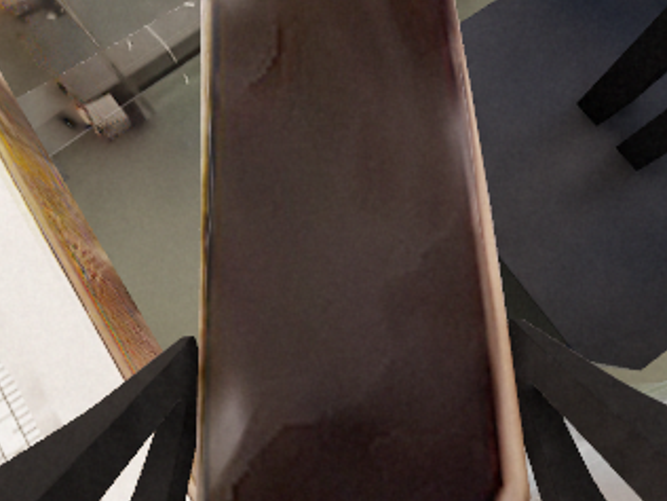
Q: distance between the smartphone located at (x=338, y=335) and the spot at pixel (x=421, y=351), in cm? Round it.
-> 2 cm.
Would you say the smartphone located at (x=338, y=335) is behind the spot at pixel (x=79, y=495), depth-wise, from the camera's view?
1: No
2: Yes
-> 2
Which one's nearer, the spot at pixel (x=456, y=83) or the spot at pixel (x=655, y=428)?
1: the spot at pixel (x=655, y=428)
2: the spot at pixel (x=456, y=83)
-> 1
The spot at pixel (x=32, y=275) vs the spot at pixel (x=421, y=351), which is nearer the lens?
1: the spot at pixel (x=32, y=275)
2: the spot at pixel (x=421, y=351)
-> 2
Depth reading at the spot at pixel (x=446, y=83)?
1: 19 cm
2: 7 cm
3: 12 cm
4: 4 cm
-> 3
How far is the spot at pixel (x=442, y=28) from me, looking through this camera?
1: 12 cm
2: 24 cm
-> 1
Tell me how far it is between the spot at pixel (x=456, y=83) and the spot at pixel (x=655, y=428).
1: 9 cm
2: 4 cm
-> 1
